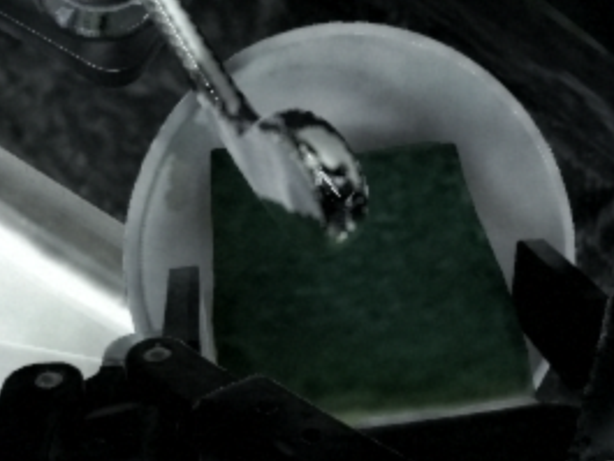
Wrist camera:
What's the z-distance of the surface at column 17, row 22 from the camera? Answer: Around 18.9 centimetres.
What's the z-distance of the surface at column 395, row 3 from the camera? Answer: Around 23.7 centimetres.
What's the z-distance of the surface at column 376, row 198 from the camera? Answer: Around 19.0 centimetres.
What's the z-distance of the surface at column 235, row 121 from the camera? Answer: Around 14.2 centimetres.
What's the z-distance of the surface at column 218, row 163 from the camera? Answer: Around 18.6 centimetres.
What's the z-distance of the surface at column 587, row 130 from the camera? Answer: Around 24.6 centimetres.
